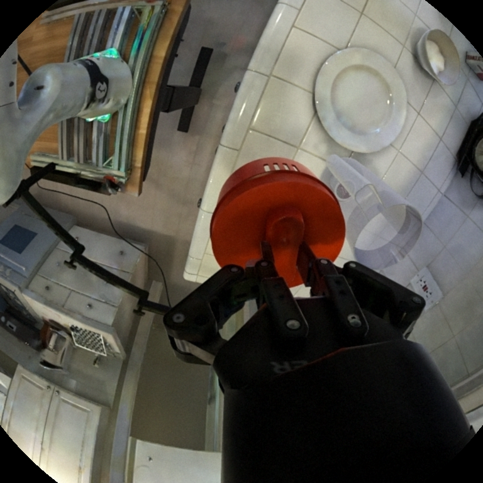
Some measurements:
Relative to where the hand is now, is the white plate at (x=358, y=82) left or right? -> right
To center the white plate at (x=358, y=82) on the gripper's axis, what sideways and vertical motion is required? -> right: 18.0 cm, up: 24.4 cm
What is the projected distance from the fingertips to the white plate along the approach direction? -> approx. 20.3 cm
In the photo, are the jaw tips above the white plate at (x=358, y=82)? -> no
